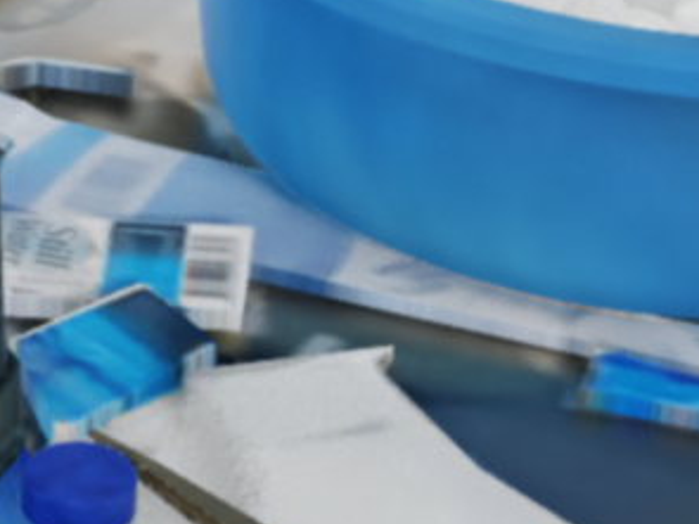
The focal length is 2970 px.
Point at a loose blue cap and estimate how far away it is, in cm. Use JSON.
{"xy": [69, 484], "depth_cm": 74.2}
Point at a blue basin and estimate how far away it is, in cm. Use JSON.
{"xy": [662, 150], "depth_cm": 79.3}
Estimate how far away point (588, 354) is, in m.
0.826
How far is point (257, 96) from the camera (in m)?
0.871
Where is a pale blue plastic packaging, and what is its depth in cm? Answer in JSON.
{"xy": [110, 167], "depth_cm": 88.8}
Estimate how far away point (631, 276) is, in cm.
82.4
